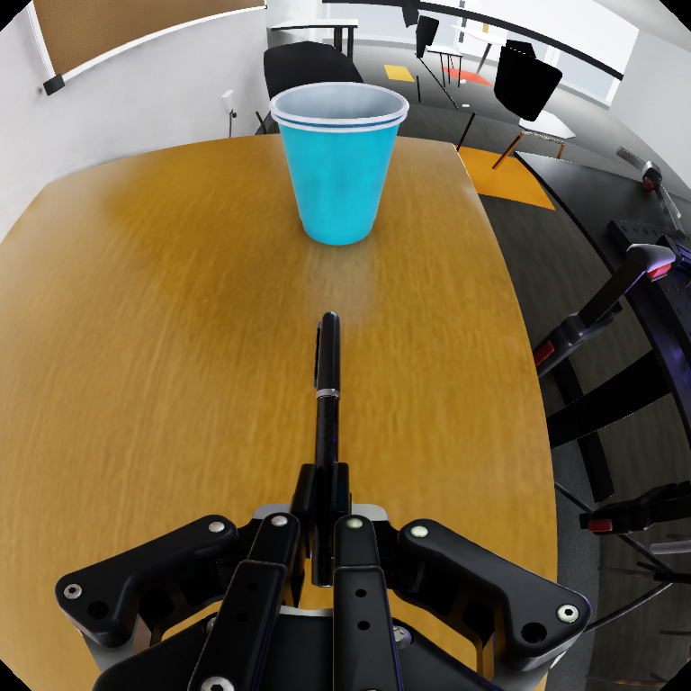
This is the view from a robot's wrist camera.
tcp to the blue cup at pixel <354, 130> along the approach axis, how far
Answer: 59 mm
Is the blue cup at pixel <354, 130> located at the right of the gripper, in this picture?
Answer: yes
